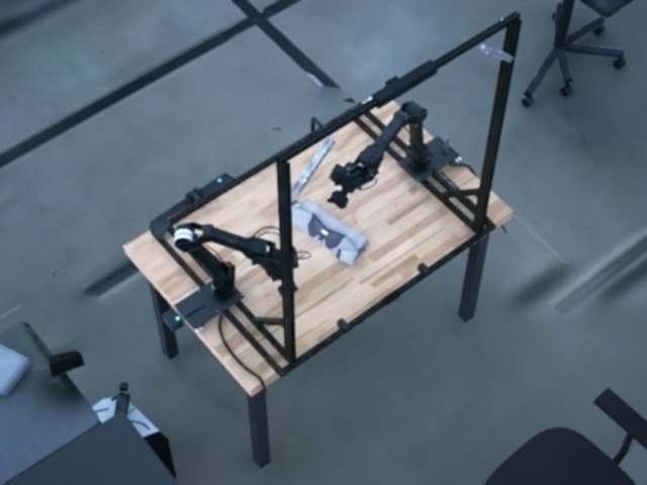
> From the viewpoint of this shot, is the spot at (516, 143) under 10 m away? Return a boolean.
True
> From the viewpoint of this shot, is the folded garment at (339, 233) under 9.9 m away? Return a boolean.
True
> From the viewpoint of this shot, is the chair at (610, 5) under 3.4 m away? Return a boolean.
False
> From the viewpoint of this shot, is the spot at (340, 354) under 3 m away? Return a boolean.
False
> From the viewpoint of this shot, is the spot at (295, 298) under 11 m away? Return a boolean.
True
